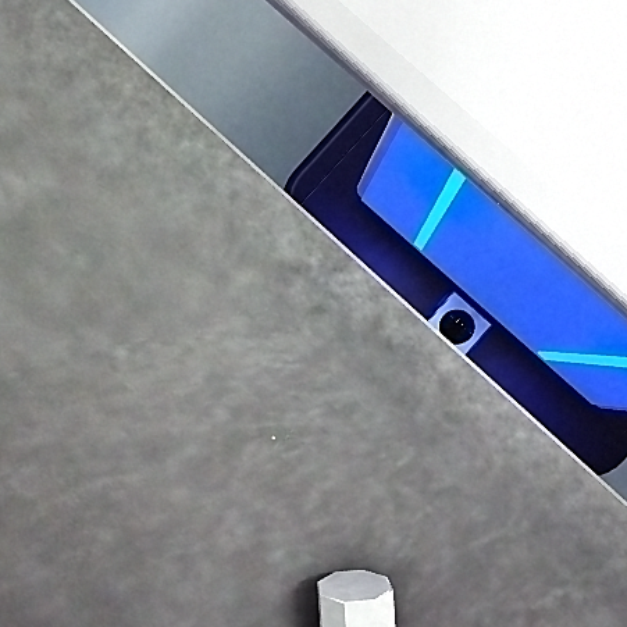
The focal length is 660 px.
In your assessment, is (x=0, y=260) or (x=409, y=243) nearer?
(x=0, y=260)

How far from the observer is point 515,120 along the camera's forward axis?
0.744 ft

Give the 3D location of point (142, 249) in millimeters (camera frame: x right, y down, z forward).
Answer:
(-58, -21, 219)

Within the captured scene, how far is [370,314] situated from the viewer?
0.223 metres

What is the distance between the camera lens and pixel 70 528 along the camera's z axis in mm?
207

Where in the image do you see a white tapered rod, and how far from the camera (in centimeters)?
(348, 606), 18.9 centimeters

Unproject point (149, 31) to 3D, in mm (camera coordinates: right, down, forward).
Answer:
(-252, -430, 1006)

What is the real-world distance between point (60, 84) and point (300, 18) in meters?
0.085

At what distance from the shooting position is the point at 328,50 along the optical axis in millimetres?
233

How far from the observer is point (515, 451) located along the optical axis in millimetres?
222

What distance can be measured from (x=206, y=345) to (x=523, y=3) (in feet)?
0.509

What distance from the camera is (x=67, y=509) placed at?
0.208 metres

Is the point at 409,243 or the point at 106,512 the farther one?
the point at 409,243

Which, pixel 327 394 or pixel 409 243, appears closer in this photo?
pixel 327 394

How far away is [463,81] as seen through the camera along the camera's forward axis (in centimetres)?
22.7

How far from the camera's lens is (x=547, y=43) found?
0.229 metres

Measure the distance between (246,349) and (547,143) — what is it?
0.120m

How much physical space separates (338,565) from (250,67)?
92.6 cm
